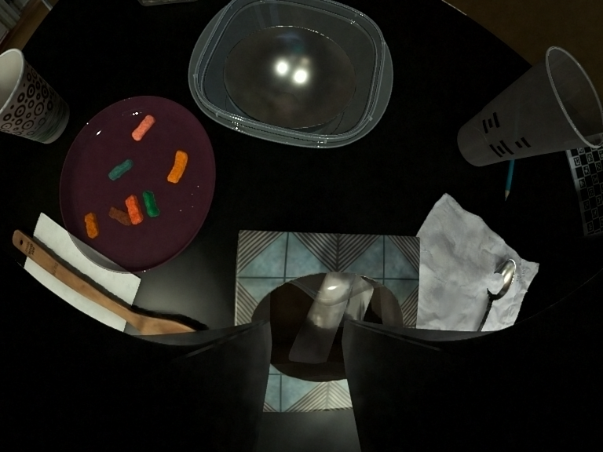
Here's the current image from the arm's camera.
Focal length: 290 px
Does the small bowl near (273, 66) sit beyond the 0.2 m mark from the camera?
yes
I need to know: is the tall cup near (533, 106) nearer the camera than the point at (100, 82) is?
yes
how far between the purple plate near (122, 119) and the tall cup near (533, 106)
0.412 m
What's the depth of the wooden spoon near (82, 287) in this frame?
0.253 m
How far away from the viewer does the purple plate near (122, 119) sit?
0.277 m
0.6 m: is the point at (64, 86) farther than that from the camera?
no
